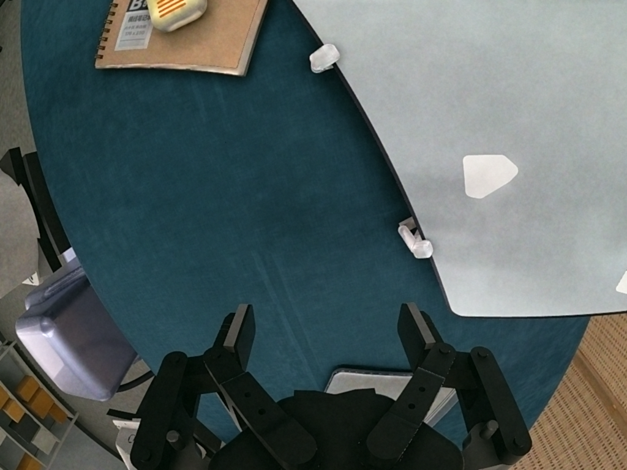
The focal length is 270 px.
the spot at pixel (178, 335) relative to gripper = left 17 centimeters, then down 11 centimeters, then forward 9 centimeters
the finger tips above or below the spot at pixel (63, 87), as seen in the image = below
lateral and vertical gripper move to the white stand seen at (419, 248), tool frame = right 6 centimeters, then up 3 centimeters
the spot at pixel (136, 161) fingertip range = 20 centimeters
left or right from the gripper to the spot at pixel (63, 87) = left
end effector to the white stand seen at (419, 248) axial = 3 centimeters
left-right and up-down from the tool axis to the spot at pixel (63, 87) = left 26 centimeters, then up 18 centimeters
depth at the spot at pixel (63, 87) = 16 centimeters
